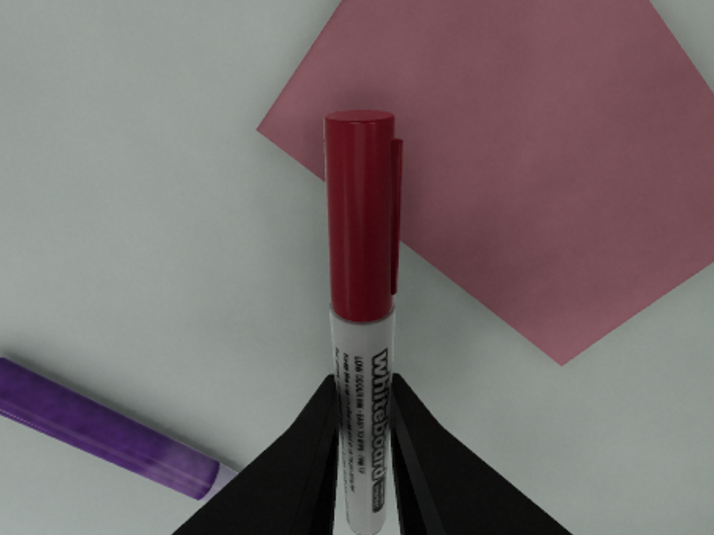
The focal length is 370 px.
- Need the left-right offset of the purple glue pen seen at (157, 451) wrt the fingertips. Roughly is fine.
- 8 cm left
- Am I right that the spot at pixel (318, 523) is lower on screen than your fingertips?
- yes
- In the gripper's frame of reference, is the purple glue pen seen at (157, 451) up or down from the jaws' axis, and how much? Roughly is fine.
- 4 cm down
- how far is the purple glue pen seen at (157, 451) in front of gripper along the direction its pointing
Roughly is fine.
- roughly 1 cm
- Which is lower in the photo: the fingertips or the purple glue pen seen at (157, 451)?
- the purple glue pen seen at (157, 451)
